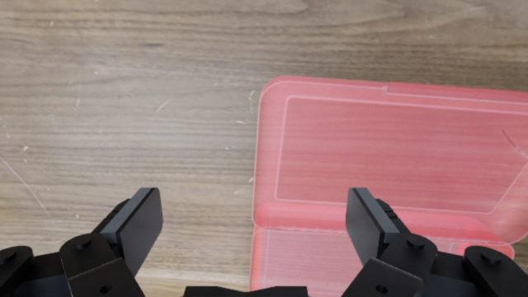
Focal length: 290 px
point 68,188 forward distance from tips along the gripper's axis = 4.5 inches
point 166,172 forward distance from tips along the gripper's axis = 4.5 inches
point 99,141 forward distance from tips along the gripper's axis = 4.5 inches
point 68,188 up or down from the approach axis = Down
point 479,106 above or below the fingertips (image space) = Above
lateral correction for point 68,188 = Left
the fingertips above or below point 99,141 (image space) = Below
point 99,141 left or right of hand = Left
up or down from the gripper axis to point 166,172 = Down
